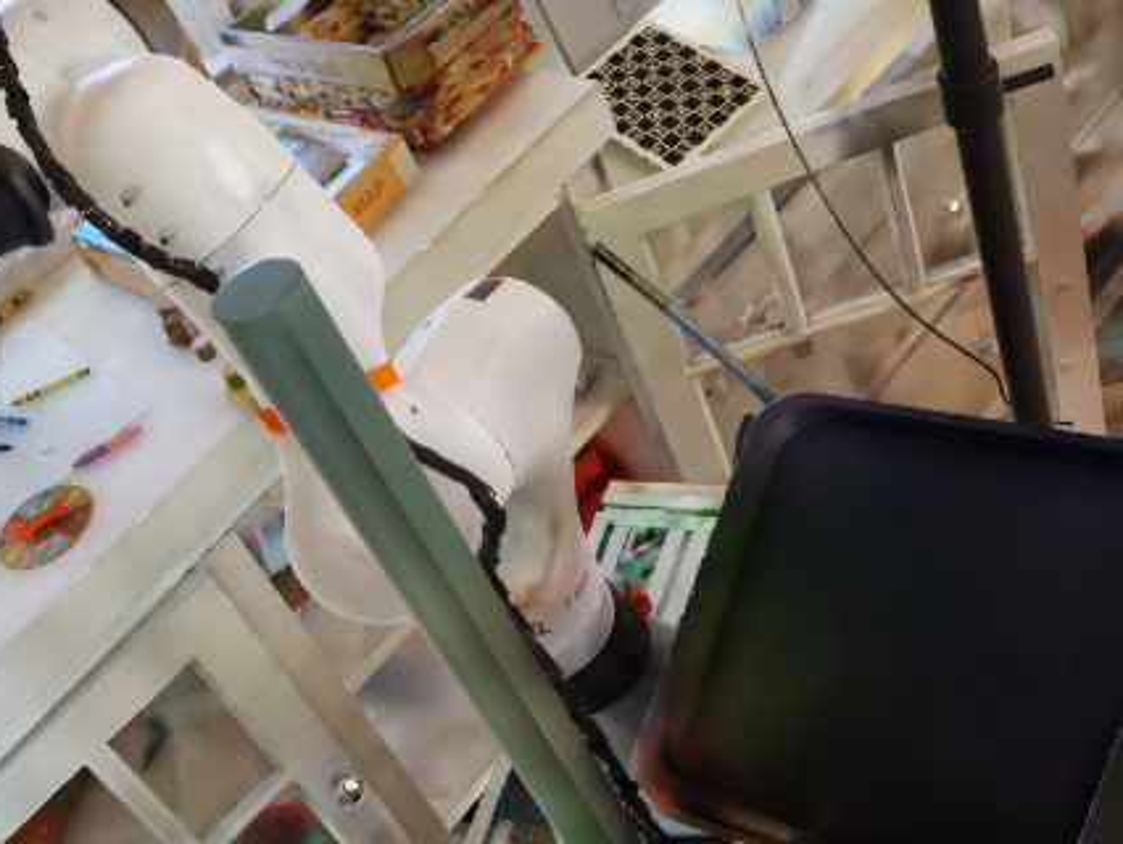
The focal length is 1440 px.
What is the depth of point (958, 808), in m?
0.798
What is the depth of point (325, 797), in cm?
150.5
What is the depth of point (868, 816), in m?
0.815
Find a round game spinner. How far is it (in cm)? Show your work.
Pixel: (40, 518)
Opposite edges: (5, 567), (84, 488)
Apparent size = √((84 - 5)² + (567 - 488)²) = 112 px
Actual size ≈ 9.6 cm
Distance from the camera = focal length × actual size / apparent size = 1440 × 9.6 / 112 = 123.4 cm
